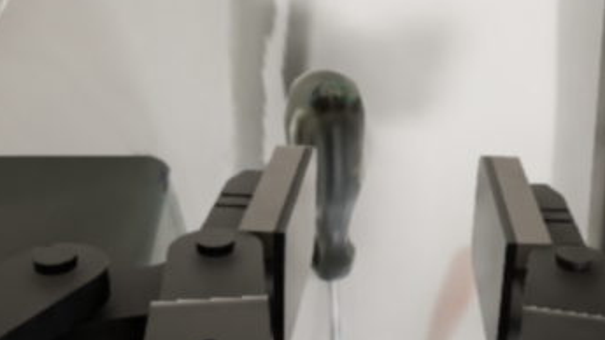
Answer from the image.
In terms of distance from the camera, by what margin does the point at x=118, y=177 exceed the point at x=65, y=267? -> 12cm.
Find the distance between the point at x=160, y=276 and the camera. -> 12cm.
The point at x=177, y=262 vs the point at x=137, y=162: is the first one farther from the camera? -> No.
Find the depth of the point at x=83, y=311. -> 11cm.
Tell me how far into the scene the point at x=121, y=253 sits, measured from the camera. -> 21cm.
The point at x=137, y=162 and the point at x=121, y=253: distance? -> 3cm.
